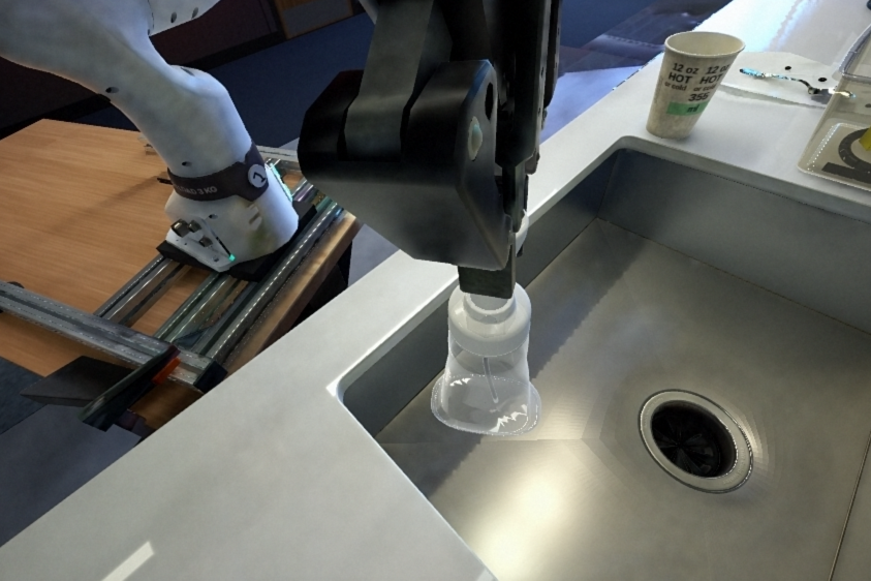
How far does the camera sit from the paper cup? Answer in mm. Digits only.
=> 463
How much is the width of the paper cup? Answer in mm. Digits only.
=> 79
